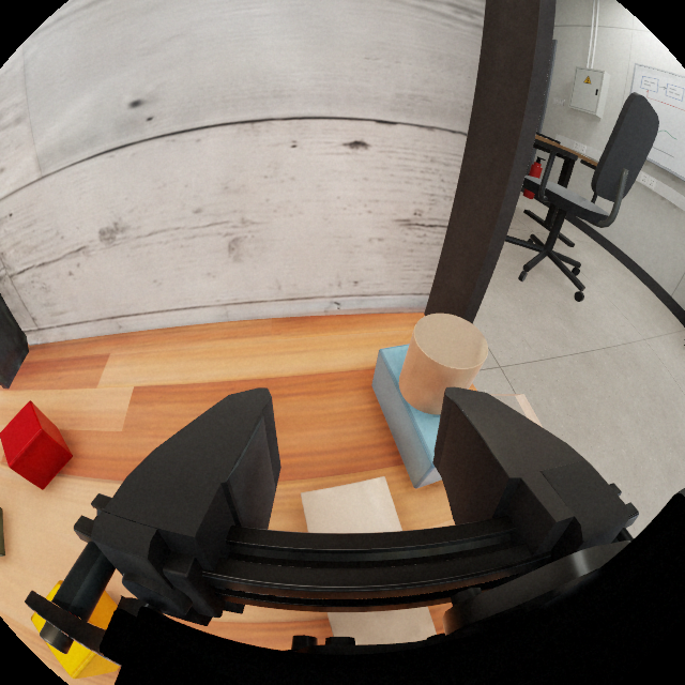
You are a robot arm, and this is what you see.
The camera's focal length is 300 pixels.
### Which lies at a shorter distance from the camera: point column 394, row 486 or point column 349, row 502?
Point column 349, row 502 is nearer the lens.

### Which lies at a shorter distance from the camera: point column 236, row 465 or the red cube located at column 35, row 440?
Point column 236, row 465 is nearer the lens.

### Is distance camera to the natural wood cylinder located at column 445, row 354 smaller than 17 centimetres? (Y/N)
Y.

### Distance of point column 277, row 624 relative to the red cube located at column 35, row 440?
Estimated: 14 centimetres.

